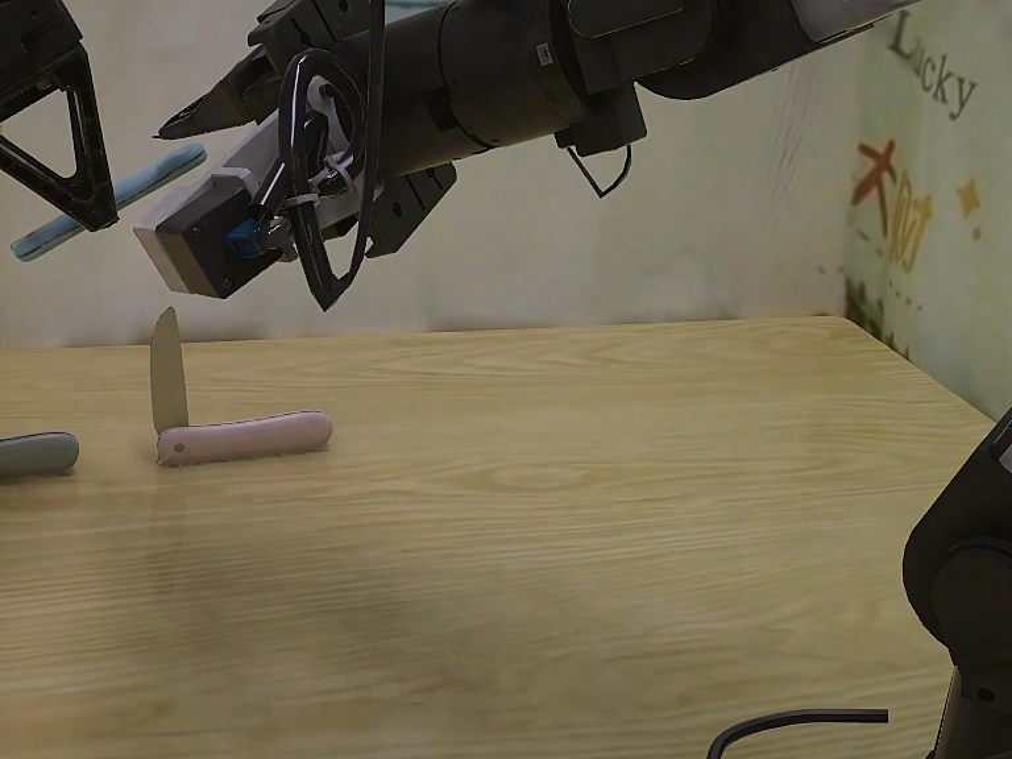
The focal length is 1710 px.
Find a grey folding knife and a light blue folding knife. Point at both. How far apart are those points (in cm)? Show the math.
Grey folding knife: pixel (53, 451), depth ≈ 83.5 cm
Light blue folding knife: pixel (145, 182), depth ≈ 72.6 cm
Offset in the image plane ≈ 13.7 cm
Depth offset = 83.5 - 72.6 = 10.9 cm
Total distance = √(offset in the image plane² + depth offset²) = √(13.7² + 10.9²) = 17.5 cm
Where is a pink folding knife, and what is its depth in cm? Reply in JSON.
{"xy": [174, 410], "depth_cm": 85.5}
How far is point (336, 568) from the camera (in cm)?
78.6
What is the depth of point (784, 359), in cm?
107.8
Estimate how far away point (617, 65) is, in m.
0.567
